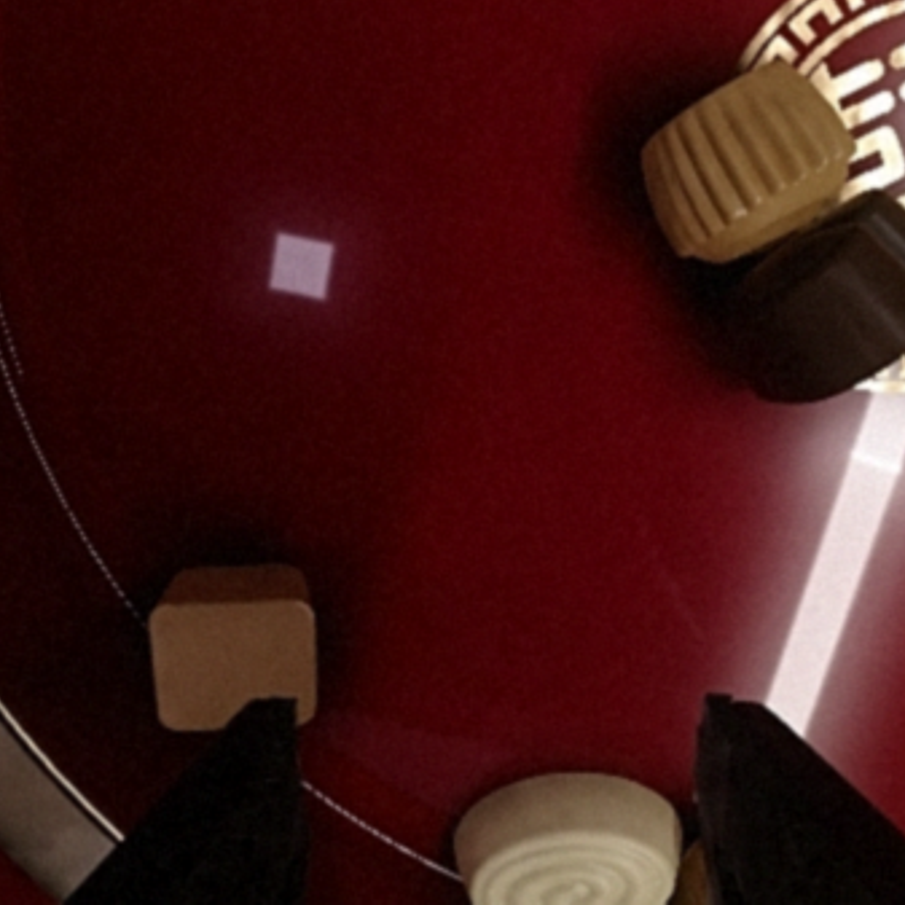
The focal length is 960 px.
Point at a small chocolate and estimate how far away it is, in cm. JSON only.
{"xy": [269, 645], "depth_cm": 14.4}
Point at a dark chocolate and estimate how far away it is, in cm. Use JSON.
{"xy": [780, 339], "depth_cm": 12.0}
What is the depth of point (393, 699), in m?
0.163
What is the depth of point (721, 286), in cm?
14.2
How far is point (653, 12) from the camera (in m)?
0.131
